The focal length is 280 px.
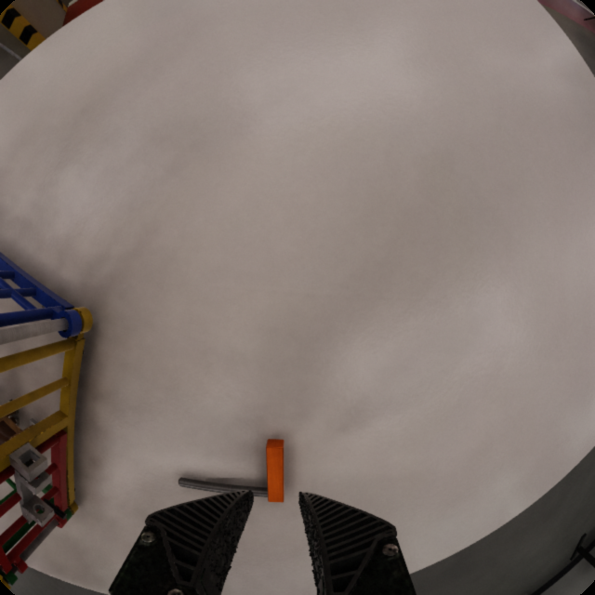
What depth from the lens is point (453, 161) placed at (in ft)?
0.43

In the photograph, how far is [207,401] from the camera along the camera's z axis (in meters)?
0.13

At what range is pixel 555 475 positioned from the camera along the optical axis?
149 mm

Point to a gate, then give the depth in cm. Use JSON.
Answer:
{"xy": [49, 425], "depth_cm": 10.4}

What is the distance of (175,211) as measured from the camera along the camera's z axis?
0.424 ft

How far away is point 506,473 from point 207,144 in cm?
29.8

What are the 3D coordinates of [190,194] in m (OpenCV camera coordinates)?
(-0.054, -0.052, 0.129)

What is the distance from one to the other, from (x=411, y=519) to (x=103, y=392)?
21.7cm

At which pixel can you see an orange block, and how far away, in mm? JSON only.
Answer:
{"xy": [272, 481], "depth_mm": 128}

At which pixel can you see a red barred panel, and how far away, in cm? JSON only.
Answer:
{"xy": [59, 461], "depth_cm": 11.0}

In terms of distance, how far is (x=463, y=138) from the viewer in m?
0.13

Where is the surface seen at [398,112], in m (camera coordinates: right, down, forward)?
(0.057, -0.105, 0.130)

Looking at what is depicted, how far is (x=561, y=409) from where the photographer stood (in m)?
0.14

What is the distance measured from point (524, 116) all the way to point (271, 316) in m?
0.23

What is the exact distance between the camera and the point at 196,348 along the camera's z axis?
133mm

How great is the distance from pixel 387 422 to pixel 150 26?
0.31m

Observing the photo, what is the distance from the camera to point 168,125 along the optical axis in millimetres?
126
